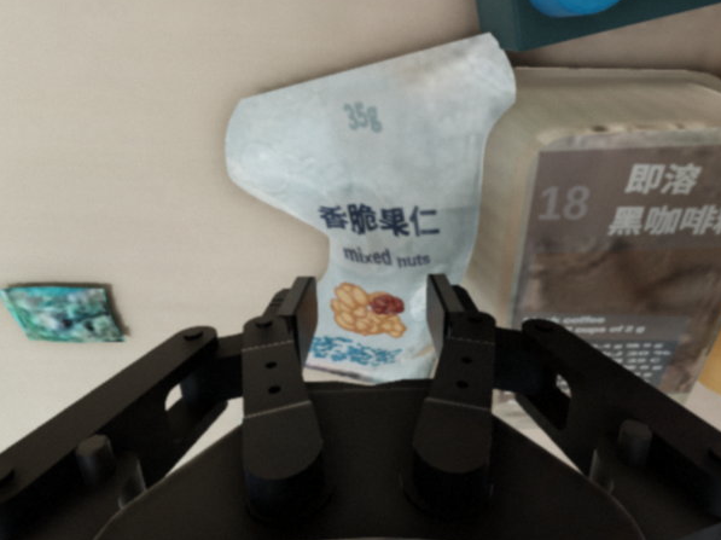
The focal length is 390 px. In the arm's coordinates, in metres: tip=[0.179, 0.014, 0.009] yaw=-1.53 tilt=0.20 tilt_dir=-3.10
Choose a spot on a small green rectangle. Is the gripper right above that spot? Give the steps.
Small green rectangle: pixel (76, 323)
Where the gripper would land: (371, 276)
Gap right in the image ≈ -0.159 m
Gap up in the image ≈ -0.041 m
Image right, in the arm's axes = (cos(yaw), sin(yaw)) = (cos(-1.53), sin(-1.53)) = (0.041, -0.999)
Image up, in the arm's axes = (-sin(yaw), cos(yaw)) = (0.999, 0.041)
Move = gap right · image right + gap up · image up = -0.159 · (0.041, -0.999) + (-0.041) · (0.999, 0.041) = (-0.047, 0.157) m
Goal = tip + move = (0.179, 0.014) + (-0.047, 0.157) = (0.132, 0.171) m
Distance to move = √((-0.047)² + 0.157²) = 0.164 m
Lined up (within 0.02 m)? 0.164 ≥ 0.02, so no
